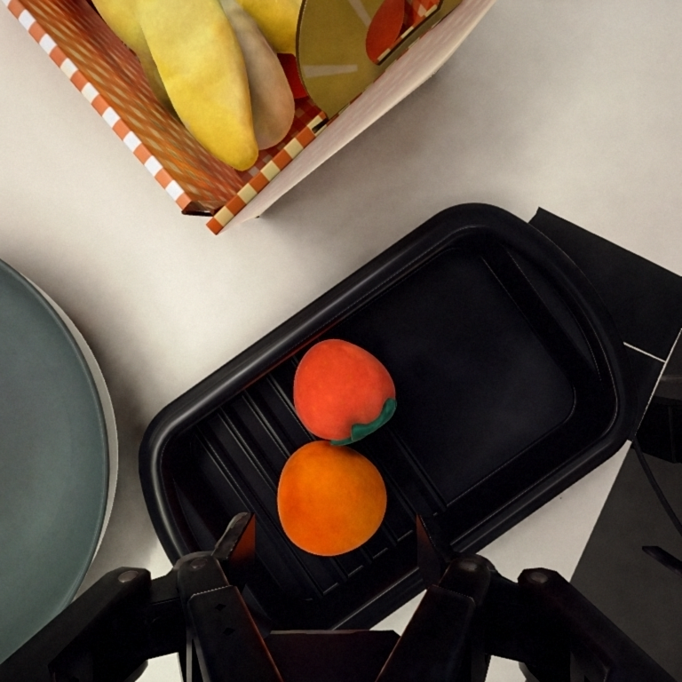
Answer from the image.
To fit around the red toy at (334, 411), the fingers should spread 0.049 m.
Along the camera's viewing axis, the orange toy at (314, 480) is 0.179 m out.
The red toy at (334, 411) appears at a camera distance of 0.171 m.
